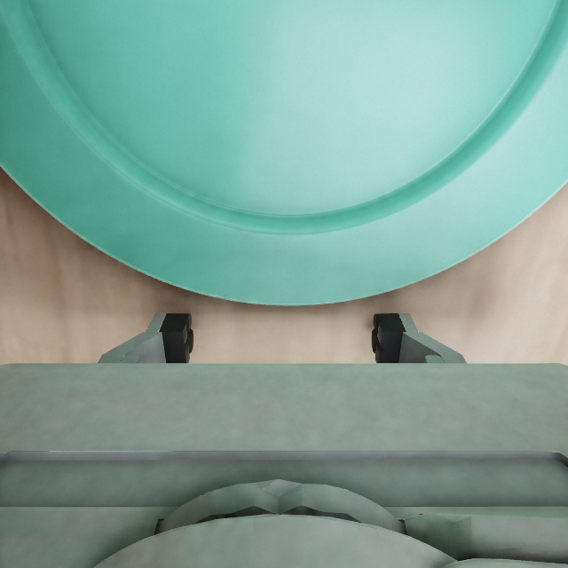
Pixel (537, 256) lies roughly 11.1cm from the fingertips.
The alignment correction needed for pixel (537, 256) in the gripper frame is 10.6cm to the right and 3.0cm up.
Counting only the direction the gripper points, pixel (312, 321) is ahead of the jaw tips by 0.6cm.
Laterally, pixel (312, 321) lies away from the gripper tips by 1.4cm to the right.
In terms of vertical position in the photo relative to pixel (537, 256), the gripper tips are further down.
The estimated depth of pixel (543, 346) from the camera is 21.3cm.
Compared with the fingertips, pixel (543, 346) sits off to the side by 12.0cm to the right.
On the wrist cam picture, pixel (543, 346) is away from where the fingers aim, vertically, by 1.5cm down.
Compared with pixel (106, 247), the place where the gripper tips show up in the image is lower.
